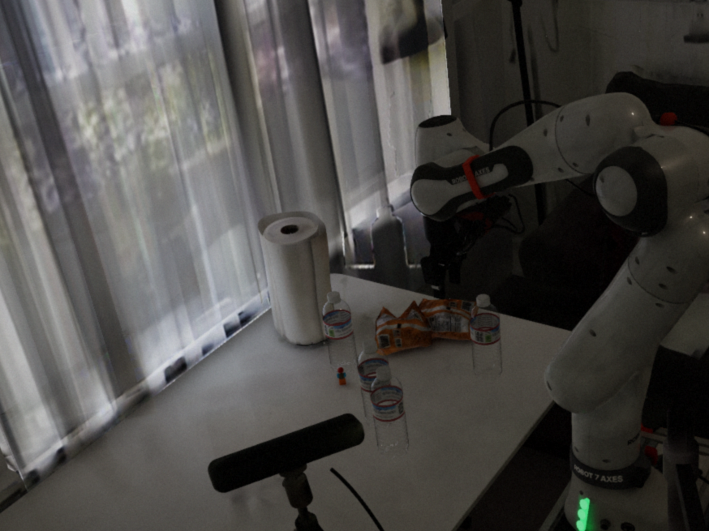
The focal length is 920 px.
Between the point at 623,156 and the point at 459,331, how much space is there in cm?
98.6

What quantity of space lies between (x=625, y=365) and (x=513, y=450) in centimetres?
48.1

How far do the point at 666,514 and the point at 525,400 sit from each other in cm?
45.7

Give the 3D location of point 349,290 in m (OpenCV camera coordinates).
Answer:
(-0.014, 0.065, 2.383)

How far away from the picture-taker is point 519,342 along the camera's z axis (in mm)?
2084

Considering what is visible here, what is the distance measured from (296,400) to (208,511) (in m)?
0.35

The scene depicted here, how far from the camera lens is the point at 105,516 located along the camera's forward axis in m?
1.76

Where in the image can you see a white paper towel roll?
(287, 268)

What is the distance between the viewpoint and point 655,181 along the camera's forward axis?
1179 mm

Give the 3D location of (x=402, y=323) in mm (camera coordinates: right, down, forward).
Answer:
(111, 133, 2113)

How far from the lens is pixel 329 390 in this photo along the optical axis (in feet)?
6.62

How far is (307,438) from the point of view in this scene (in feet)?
3.29

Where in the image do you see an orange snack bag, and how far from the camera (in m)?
(393, 329), 2.111 m

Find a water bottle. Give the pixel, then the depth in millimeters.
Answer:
(485,319), 1895 millimeters

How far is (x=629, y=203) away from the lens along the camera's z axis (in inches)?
47.02

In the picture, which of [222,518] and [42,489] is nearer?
[222,518]

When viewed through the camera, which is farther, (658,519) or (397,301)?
(397,301)

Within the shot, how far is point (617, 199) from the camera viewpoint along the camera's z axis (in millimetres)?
1201

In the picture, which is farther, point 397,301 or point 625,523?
point 397,301

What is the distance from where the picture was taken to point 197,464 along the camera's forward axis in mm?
1859
